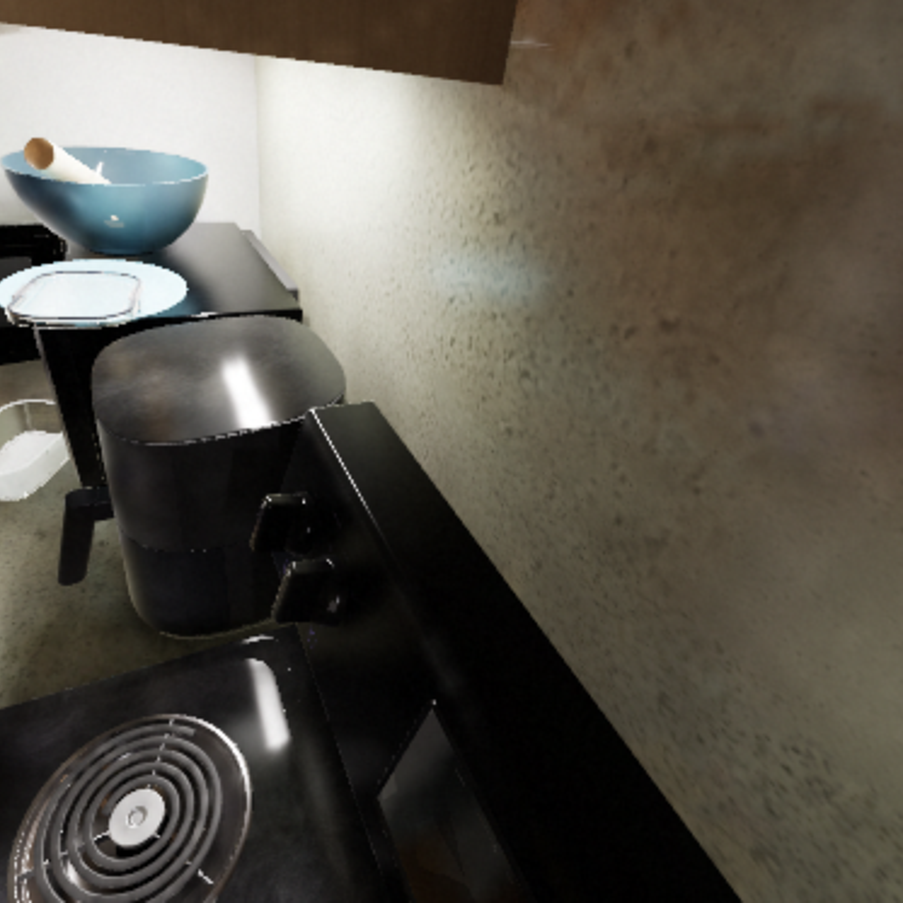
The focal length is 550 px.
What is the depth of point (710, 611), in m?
0.30
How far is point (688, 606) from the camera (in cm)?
31.3
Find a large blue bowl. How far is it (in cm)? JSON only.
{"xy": [114, 211], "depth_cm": 79.6}
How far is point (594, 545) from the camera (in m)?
0.38
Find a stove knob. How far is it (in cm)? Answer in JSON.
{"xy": [315, 589], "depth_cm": 38.2}
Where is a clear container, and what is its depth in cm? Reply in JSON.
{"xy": [1, 446], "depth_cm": 89.7}
